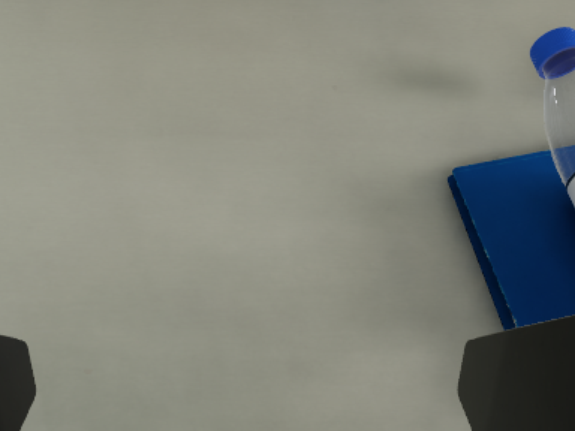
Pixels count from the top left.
range to the spot at [421, 243] ... 15.8 in
spatial distance the spot at [396, 117] to the spot at [403, 309] ... 5.4 in
range to the spot at [277, 47] ... 18.2 in
depth reading for the spot at [249, 133] ... 16.9 in
